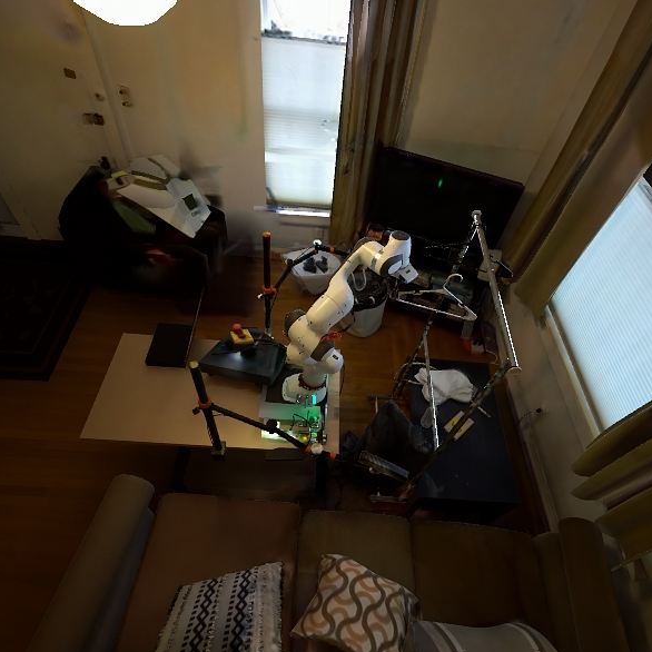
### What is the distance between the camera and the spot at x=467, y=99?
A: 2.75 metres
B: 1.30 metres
A

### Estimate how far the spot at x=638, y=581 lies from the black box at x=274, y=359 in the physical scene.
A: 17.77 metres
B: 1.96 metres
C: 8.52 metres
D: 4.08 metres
B

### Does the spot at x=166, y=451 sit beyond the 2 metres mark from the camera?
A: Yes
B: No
A

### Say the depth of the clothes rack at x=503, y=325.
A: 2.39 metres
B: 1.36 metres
B

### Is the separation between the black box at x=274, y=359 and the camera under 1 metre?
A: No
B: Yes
A

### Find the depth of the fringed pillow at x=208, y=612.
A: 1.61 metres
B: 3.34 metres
A

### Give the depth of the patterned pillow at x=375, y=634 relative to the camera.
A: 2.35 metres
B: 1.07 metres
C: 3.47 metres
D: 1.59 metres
D

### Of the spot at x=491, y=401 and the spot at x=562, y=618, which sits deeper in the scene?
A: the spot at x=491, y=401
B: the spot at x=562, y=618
A

